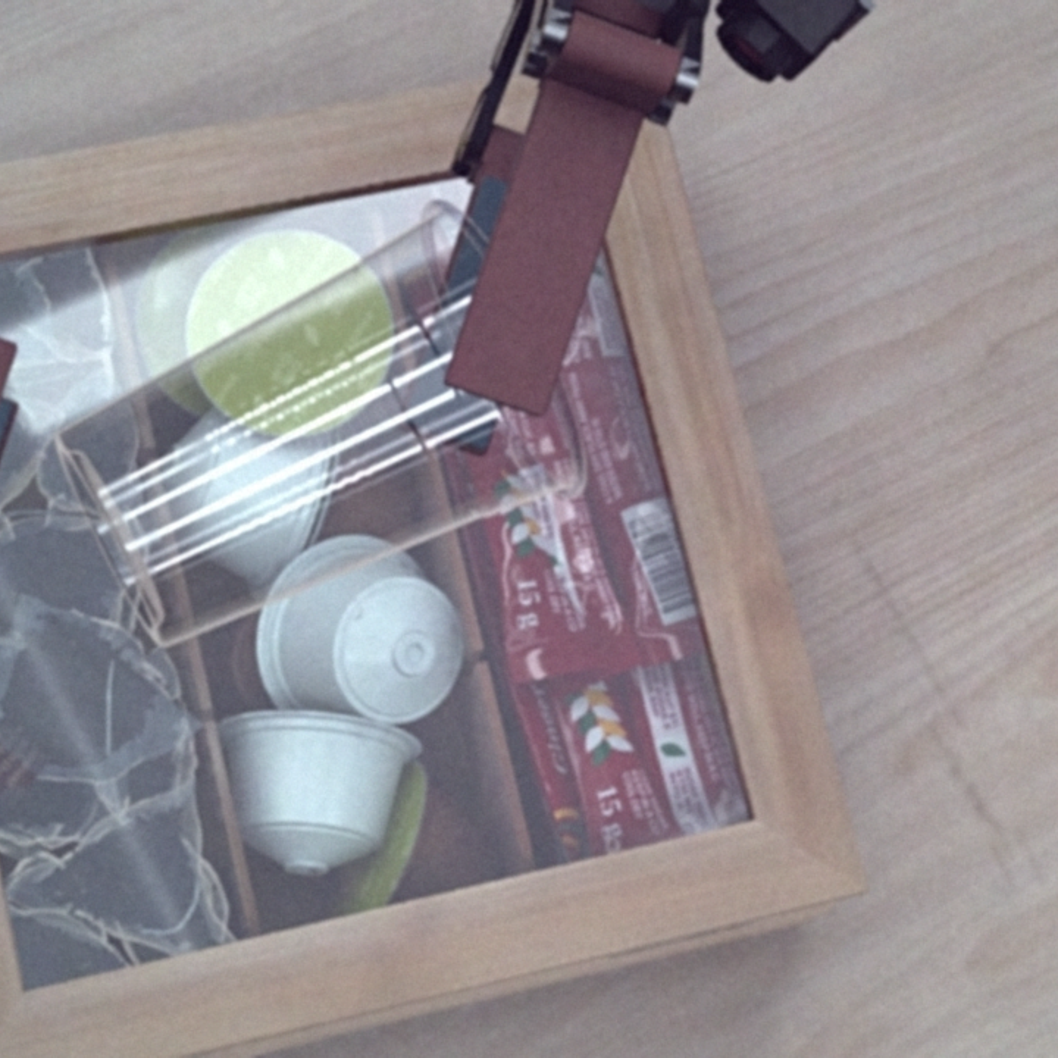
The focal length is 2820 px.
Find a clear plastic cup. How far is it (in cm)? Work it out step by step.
Position in the image: (219, 475)
Edges: (253, 320), (383, 558)
Size in the image = √((383 - 253)² + (558 - 320)²) = 271 px
Physical size ≈ 5.5 cm
Depth = focal length · physical size / size in the image = 2820 · 5.5 / 271 = 57.2 cm
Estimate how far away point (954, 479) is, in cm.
82.4
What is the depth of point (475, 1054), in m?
0.765
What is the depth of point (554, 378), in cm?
56.0
